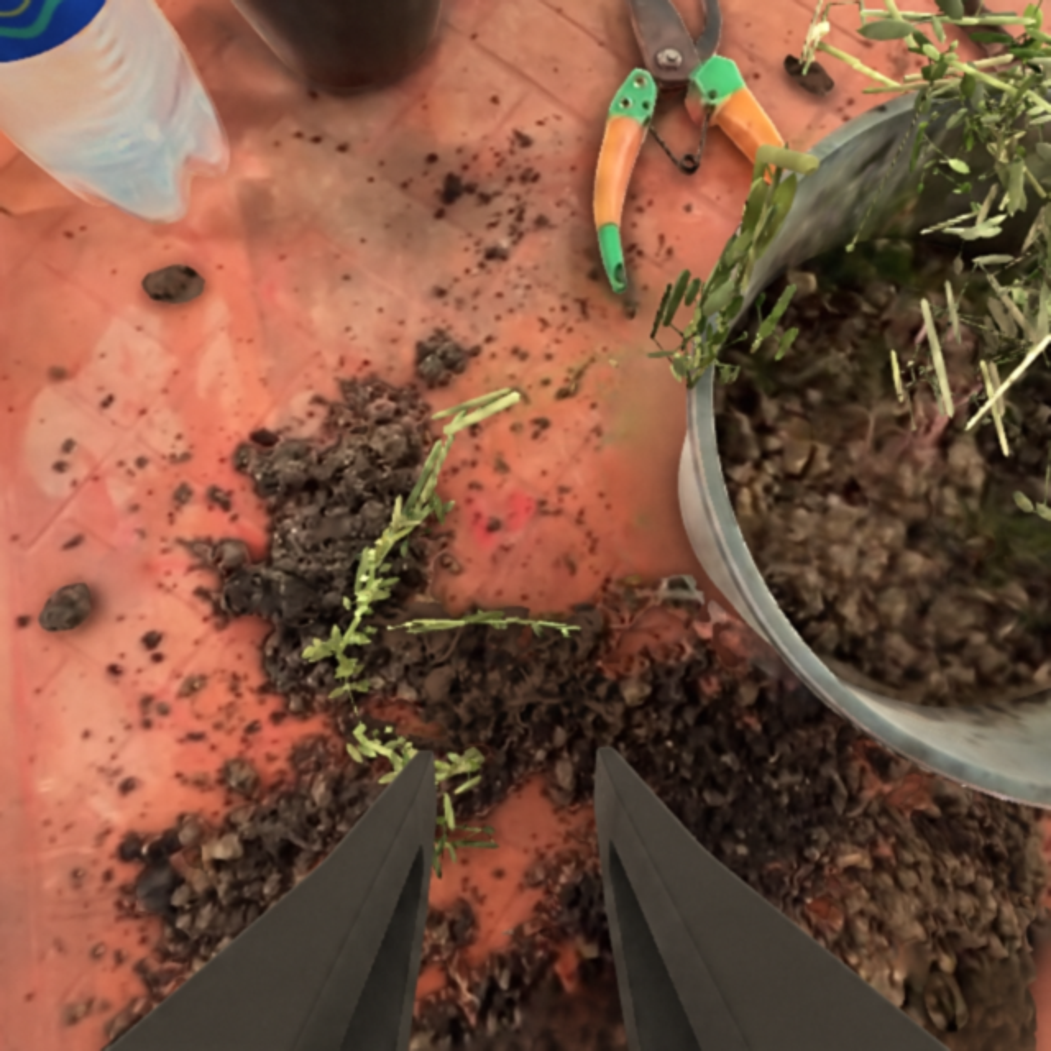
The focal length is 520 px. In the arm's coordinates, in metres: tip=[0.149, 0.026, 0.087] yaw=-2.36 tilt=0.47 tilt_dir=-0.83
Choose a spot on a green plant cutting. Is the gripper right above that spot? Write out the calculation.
Green plant cutting: pixel (414, 516)
Going straight down, the gripper lands at: (508, 664)
Gap right in the image ~ -0.041 m
Gap up in the image ~ 0.068 m
Image right, in the arm's axes = (cos(yaw), sin(yaw)) = (cos(-2.36), sin(-2.36)) = (-0.710, -0.704)
Image up, in the arm's axes = (-sin(yaw), cos(yaw)) = (0.704, -0.710)
Move = gap right * image right + gap up * image up = -0.041 * (-0.710, -0.704) + 0.068 * (0.704, -0.710) = (0.077, -0.019) m
New position = tip + move = (0.149, 0.026) + (0.077, -0.019) = (0.226, 0.007) m
Distance to move = sqrt(0.077**2 + (-0.019)**2) = 0.079 m
Lined up (within 0.02 m)? 0.079 >= 0.02, so no
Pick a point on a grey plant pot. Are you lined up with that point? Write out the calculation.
Grey plant pot: pixel (992, 196)
Going straight down, the gripper lands at: (508, 664)
Gap right in the image ~ 0.144 m
Gap up in the image ~ 0.150 m
Image right, in the arm's axes = (cos(yaw), sin(yaw)) = (cos(-2.36), sin(-2.36)) = (-0.710, -0.704)
Image up, in the arm's axes = (-sin(yaw), cos(yaw)) = (0.704, -0.710)
Move = gap right * image right + gap up * image up = 0.144 * (-0.710, -0.704) + 0.150 * (0.704, -0.710) = (0.003, -0.208) m
New position = tip + move = (0.149, 0.026) + (0.003, -0.208) = (0.152, -0.182) m
Distance to move = sqrt(0.003**2 + (-0.208)**2) = 0.208 m
Lined up (within 0.02 m)? 0.208 >= 0.02, so no
